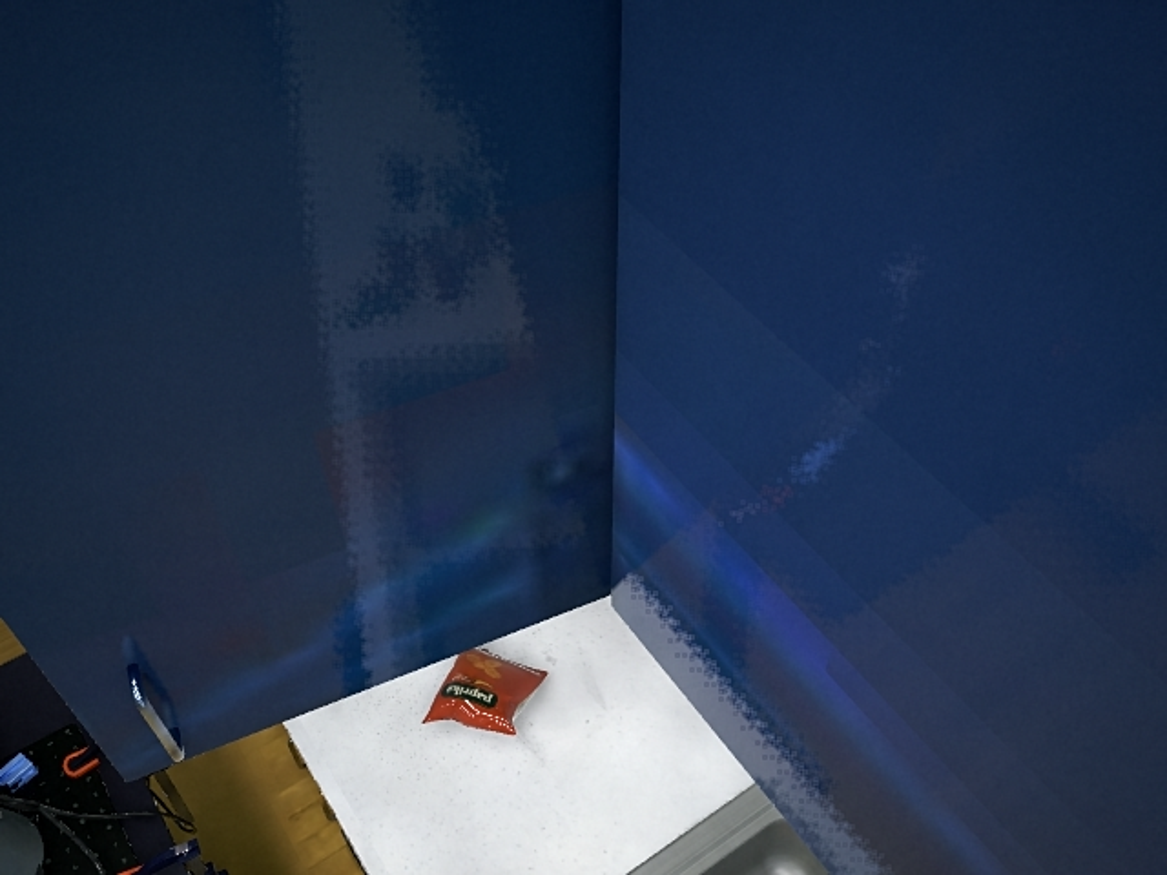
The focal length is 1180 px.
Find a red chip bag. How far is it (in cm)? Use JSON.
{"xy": [496, 691], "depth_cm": 153.2}
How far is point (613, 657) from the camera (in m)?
1.639
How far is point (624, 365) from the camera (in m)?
0.778
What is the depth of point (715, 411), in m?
0.699
